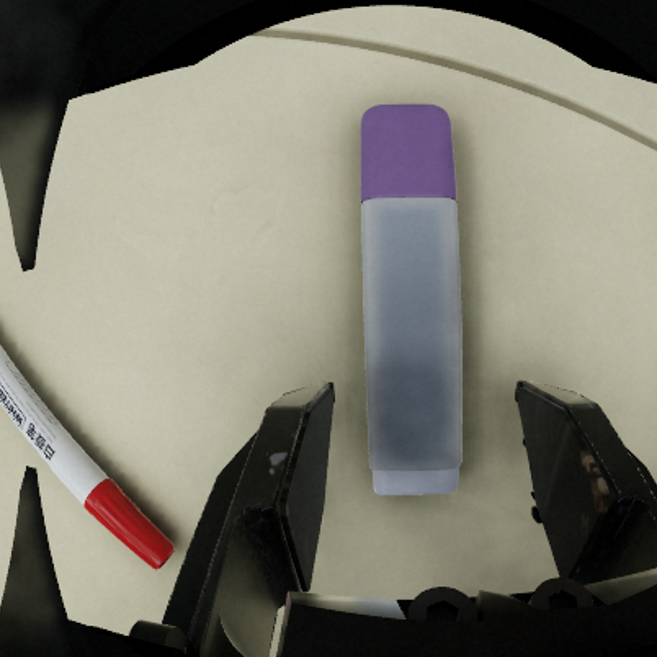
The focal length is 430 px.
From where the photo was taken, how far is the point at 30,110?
1.3cm

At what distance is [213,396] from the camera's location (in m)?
0.136

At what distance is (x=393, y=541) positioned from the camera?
12.6 centimetres

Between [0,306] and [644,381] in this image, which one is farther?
[0,306]

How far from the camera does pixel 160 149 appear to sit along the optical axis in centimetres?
14.2

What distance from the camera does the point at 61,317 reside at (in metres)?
0.147

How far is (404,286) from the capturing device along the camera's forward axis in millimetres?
113

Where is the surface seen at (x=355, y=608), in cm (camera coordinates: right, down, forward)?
(0.1, 2.1, 2.7)

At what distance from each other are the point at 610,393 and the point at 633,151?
8.8cm

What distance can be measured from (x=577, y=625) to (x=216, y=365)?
0.127 meters

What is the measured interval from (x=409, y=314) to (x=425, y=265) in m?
0.014

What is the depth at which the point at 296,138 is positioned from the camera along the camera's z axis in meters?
0.135

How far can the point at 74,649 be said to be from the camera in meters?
0.012

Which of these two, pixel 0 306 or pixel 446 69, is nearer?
pixel 446 69

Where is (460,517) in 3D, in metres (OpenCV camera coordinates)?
(0.041, 0.060, 0.123)

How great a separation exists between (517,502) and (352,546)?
56 millimetres

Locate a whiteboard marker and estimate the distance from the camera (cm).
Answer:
[72, 463], 13.1 cm
